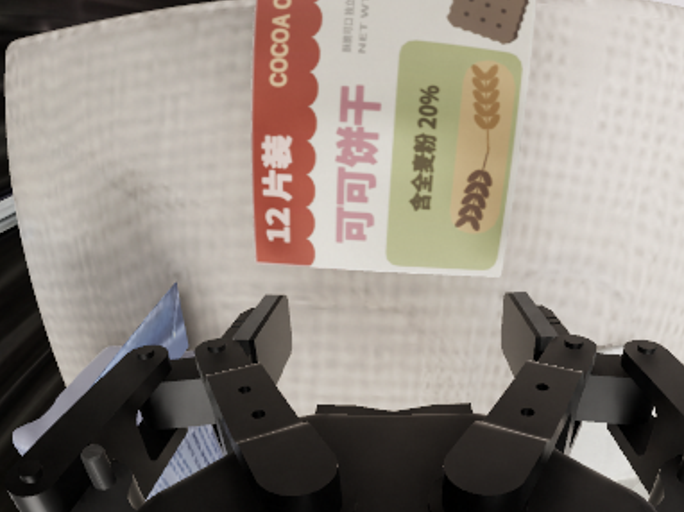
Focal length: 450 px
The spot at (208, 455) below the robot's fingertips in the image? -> yes
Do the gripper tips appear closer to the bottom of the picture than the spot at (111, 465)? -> no
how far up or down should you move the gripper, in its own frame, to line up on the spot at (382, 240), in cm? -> 2.2 cm up
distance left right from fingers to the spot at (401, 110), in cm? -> 0.2 cm to the right
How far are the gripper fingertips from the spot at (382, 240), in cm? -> around 3.2 cm
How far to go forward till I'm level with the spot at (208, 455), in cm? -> around 2.2 cm
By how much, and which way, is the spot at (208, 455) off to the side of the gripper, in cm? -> 9.5 cm to the left
